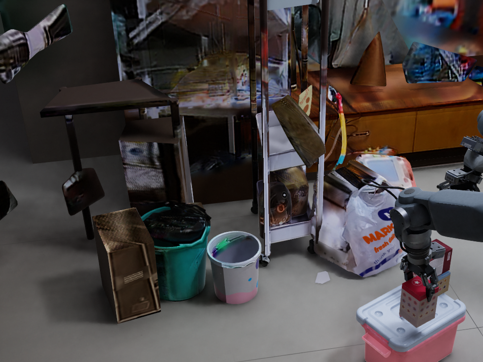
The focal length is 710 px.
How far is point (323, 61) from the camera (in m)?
2.18
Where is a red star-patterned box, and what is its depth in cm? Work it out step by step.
Location: (419, 310)
Opposite edges: (400, 299), (436, 304)
Apparent size = sqrt((436 - 400)^2 + (304 - 299)^2) = 36 px
Physical size: about 9.5 cm
Depth = focal length * physical size / apparent size = 710 * 9.5 / 36 = 187.4 cm
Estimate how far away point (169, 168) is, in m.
2.36
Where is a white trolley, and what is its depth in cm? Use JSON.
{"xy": [286, 170], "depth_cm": 262.5}
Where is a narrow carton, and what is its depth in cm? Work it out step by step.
Location: (132, 267)
Opposite edges: (119, 210), (136, 318)
Apparent size = sqrt((136 - 119)^2 + (318 - 210)^2) = 109 px
Physical size: about 35.8 cm
Depth = focal length * physical size / apparent size = 710 * 35.8 / 109 = 233.2 cm
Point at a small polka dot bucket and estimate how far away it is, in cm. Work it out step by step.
Location: (244, 253)
Opposite edges: (234, 230), (234, 304)
Apparent size = 304 - 230 = 74 px
Physical size: about 24.5 cm
Depth = focal length * physical size / apparent size = 710 * 24.5 / 74 = 235.1 cm
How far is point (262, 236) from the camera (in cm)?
252.5
